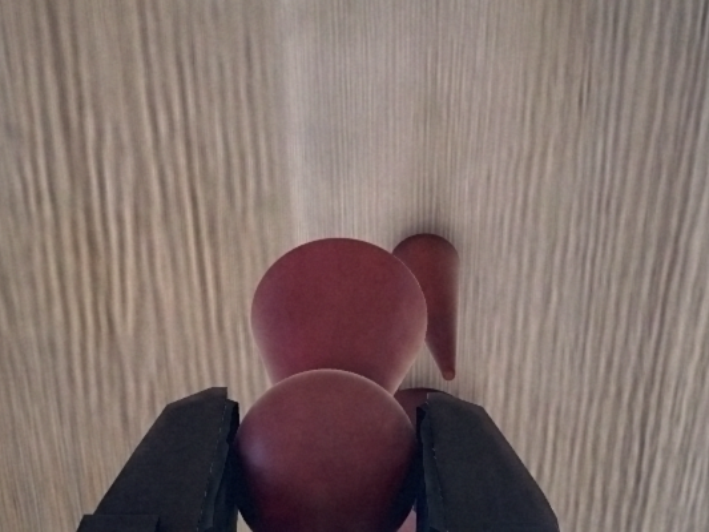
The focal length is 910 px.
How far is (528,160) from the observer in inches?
11.37

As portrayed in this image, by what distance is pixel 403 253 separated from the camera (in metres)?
0.291

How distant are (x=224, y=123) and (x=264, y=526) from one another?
0.549ft

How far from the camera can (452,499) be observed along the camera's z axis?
5.13 inches

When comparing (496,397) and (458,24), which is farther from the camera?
(496,397)

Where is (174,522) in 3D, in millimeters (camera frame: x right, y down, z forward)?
(-25, 35, 125)

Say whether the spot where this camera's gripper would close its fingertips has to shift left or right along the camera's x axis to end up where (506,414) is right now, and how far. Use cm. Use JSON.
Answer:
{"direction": "right", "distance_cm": 5.9}

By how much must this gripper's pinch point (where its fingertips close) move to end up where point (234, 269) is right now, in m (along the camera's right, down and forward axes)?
(-0.035, -0.031, 0.138)

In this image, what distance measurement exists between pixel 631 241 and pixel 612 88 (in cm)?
5.2

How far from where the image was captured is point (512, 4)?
0.888 feet

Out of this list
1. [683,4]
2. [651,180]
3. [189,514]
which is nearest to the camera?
[189,514]

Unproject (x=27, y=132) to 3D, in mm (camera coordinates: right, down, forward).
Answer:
(-102, -42, 282)

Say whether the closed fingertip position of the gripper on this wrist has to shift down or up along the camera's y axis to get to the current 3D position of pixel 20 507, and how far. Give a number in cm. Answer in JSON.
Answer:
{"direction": "down", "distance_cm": 5.8}

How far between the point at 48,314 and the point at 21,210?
0.037 m

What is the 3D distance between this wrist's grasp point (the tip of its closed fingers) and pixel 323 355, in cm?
1.6

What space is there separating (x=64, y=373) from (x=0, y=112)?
9.2 cm

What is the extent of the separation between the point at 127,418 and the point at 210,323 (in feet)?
0.160

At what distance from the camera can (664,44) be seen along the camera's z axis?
27.6cm

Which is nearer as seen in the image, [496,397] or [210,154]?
[210,154]

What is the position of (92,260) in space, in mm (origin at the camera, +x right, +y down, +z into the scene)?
(-86, -2, 299)

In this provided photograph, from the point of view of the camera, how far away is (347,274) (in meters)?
0.186

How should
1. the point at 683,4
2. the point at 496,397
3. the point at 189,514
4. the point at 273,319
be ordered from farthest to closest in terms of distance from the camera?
the point at 496,397, the point at 683,4, the point at 273,319, the point at 189,514

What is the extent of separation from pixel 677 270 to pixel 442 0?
0.392 ft

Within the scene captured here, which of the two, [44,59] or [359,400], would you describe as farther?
[44,59]

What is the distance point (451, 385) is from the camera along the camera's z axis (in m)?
0.319

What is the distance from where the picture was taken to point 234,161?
287mm

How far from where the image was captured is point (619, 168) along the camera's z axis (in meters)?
0.290
